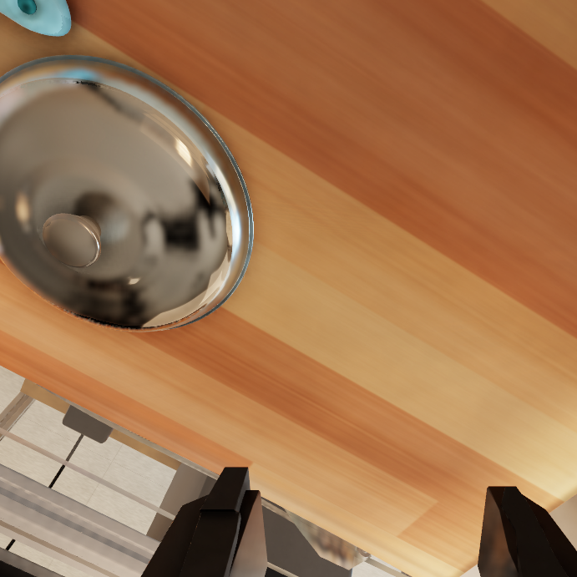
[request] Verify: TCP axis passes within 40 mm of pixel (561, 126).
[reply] no
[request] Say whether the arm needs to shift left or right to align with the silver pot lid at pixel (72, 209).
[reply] Left.
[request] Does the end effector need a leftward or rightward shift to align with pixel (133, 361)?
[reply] I'm going with left.
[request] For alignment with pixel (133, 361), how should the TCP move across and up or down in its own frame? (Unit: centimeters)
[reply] Shift 8.2 cm left and 2.0 cm down.
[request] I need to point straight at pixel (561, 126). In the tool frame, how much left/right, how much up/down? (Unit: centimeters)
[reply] Move 4.9 cm right and 6.9 cm up.
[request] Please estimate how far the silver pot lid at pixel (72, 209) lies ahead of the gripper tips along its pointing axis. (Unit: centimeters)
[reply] The silver pot lid at pixel (72, 209): 6.7 cm.
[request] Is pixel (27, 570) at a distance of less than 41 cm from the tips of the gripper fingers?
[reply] yes
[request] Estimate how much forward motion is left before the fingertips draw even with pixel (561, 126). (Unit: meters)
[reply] About 0.061 m.
